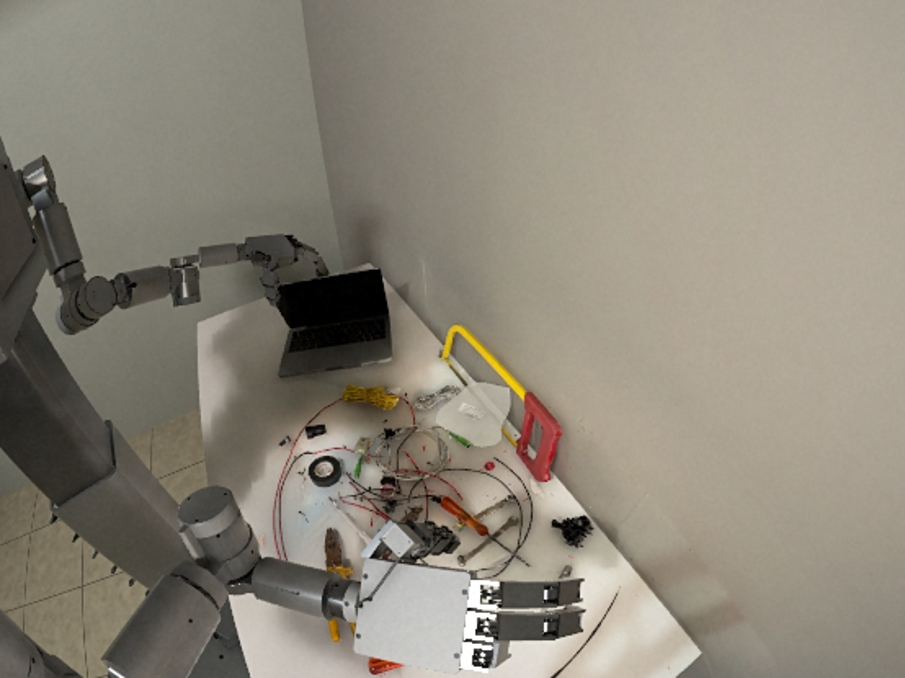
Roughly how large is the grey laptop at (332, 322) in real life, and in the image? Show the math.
Real span ≈ 30.0 cm
Endpoints: (289, 330), (388, 313)
Apparent span = √((388 − 289)² + (330 − 313)²) = 100 px
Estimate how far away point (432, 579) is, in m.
0.350
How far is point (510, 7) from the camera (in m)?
0.404
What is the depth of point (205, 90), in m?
1.186
